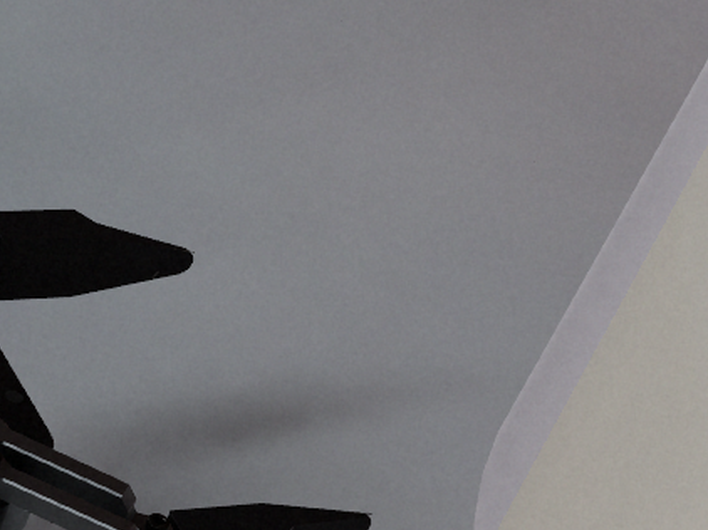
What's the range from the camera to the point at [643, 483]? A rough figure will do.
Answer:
Approximately 49 cm
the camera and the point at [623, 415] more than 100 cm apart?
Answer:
No
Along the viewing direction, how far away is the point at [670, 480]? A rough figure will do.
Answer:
Approximately 49 cm
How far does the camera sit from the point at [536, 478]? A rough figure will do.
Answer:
Approximately 53 cm
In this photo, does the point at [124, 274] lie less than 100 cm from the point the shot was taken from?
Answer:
Yes
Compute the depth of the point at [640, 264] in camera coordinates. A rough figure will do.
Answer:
Approximately 50 cm
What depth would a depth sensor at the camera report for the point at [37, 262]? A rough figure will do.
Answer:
Approximately 70 cm
